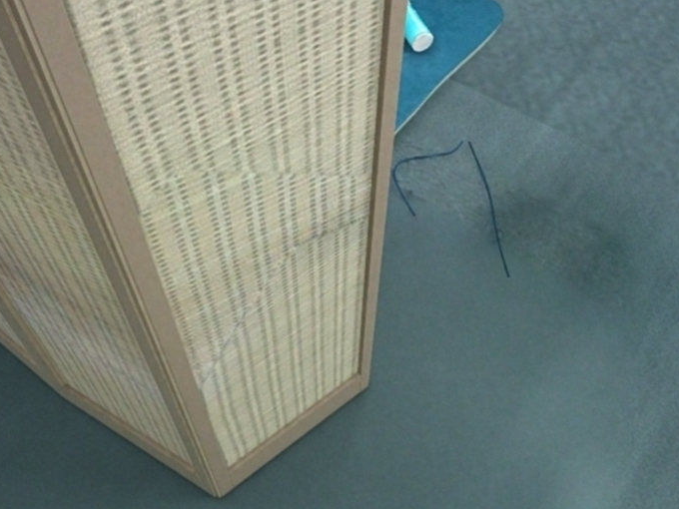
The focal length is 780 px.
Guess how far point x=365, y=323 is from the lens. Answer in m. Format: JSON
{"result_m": 1.580}
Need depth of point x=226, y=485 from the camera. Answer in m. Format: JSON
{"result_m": 1.678}
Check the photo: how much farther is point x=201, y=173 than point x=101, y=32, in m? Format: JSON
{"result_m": 0.226}
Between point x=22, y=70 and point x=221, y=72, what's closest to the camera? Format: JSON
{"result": "point x=22, y=70"}
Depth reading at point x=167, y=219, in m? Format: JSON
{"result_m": 0.959}
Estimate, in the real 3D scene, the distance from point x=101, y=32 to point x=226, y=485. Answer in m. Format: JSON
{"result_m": 1.191}
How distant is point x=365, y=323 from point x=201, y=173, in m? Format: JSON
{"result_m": 0.717}
